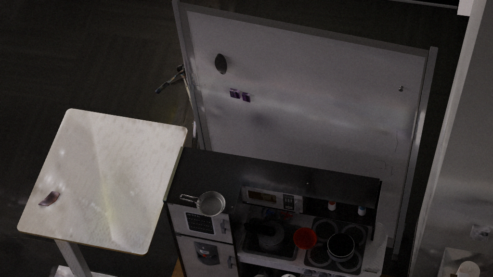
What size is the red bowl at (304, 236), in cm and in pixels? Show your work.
Actual span ≈ 10.9 cm
Edge pixels: (293, 238), (317, 238)
Span in pixels = 317 - 293 = 24 px
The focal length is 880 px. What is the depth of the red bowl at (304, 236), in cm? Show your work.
Depth = focal length · actual span / span in pixels = 880 · 10.9 / 24 = 399.7 cm
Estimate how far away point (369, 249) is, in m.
3.986
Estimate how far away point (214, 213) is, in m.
3.715
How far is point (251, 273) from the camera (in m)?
4.431
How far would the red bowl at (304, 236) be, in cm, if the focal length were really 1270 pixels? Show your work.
Depth = focal length · actual span / span in pixels = 1270 · 10.9 / 24 = 576.8 cm
